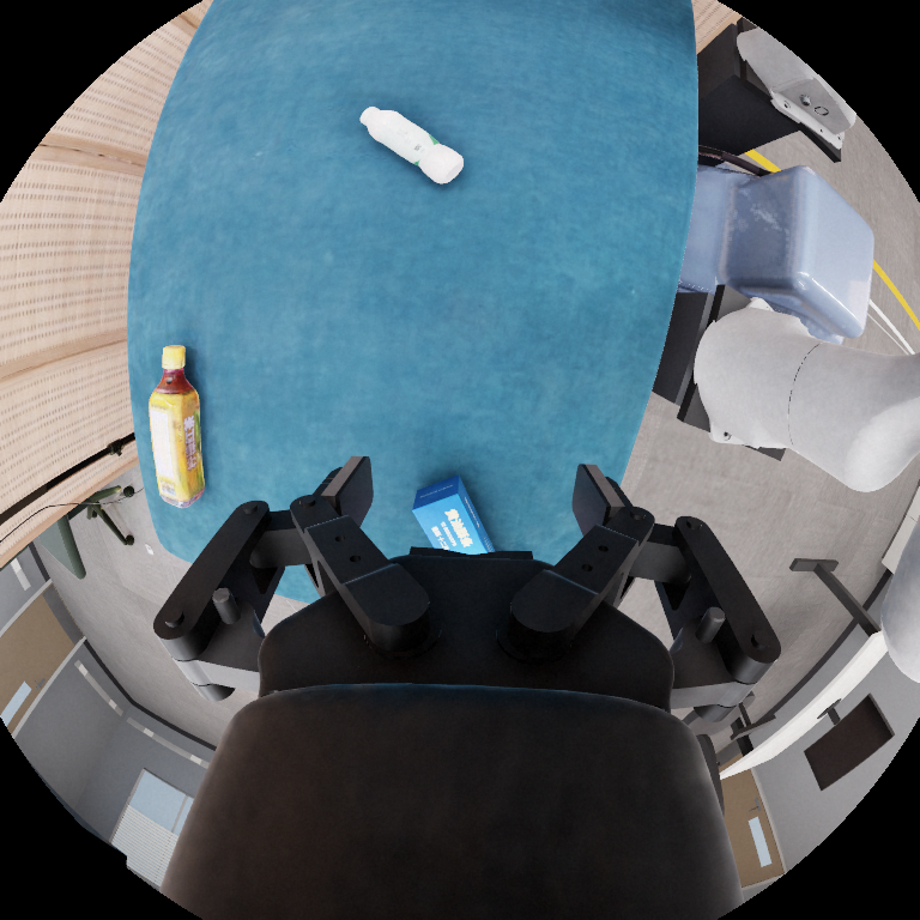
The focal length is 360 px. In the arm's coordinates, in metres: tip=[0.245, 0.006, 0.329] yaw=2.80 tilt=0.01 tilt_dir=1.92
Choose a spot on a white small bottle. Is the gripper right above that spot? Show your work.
White small bottle: at (448, 159)
Where the gripper would land: (474, 375)
Offset right in the image ~ -0.029 m
Offset up in the image ~ 0.215 m
Image right, in the arm's axes = (cos(yaw), sin(yaw)) = (cos(2.80), sin(2.80)) = (-0.942, 0.335)
Image up, in the arm's axes = (-sin(yaw), cos(yaw)) = (-0.335, -0.942)
Move = offset right * image right + offset up * image up = -0.029 * (-0.942, 0.335) + 0.215 * (-0.335, -0.942) = (-0.045, -0.212) m
New position = tip + move = (0.245, 0.006) + (-0.045, -0.212) = (0.200, -0.206) m
Distance to move = sqrt((-0.045)**2 + (-0.212)**2) = 0.217 m
Lined up (within 0.02 m)? 0.217 >= 0.02, so no
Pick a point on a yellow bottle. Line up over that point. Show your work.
Yellow bottle: at (175, 407)
Where the gripper would land: (474, 375)
Offset right in the image ~ -0.352 m
Offset up in the image ~ -0.019 m
Image right, in the arm's axes = (cos(yaw), sin(yaw)) = (cos(2.80), sin(2.80)) = (-0.942, 0.335)
Image up, in the arm's axes = (-sin(yaw), cos(yaw)) = (-0.335, -0.942)
Move = offset right * image right + offset up * image up = -0.352 * (-0.942, 0.335) + (-0.019) * (-0.335, -0.942) = (0.338, -0.100) m
New position = tip + move = (0.245, 0.006) + (0.338, -0.100) = (0.583, -0.094) m
Distance to move = sqrt(0.338**2 + (-0.100)**2) = 0.352 m
Lined up before moving (within 0.02 m)? 0.352 >= 0.02, so no
